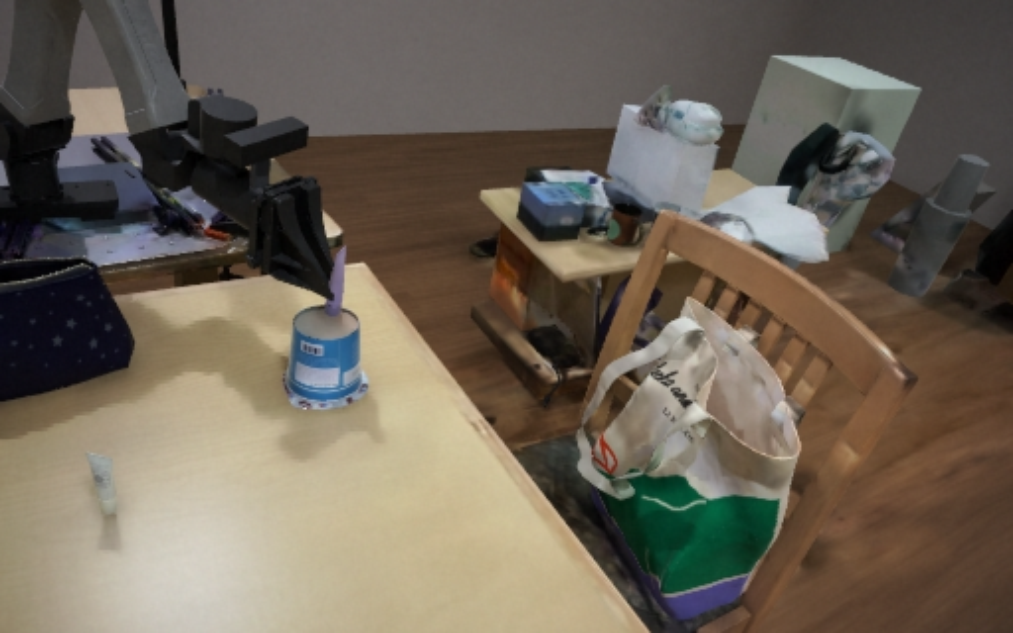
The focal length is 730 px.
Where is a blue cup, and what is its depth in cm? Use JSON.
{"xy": [337, 384], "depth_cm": 81.2}
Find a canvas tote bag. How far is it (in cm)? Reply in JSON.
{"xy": [709, 479], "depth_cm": 94.8}
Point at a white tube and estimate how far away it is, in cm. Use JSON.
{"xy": [101, 465], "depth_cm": 62.7}
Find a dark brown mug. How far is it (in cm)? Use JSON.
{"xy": [626, 222], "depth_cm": 195.5}
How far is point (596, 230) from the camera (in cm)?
202.9
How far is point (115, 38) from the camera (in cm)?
78.1
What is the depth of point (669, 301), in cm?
242.7
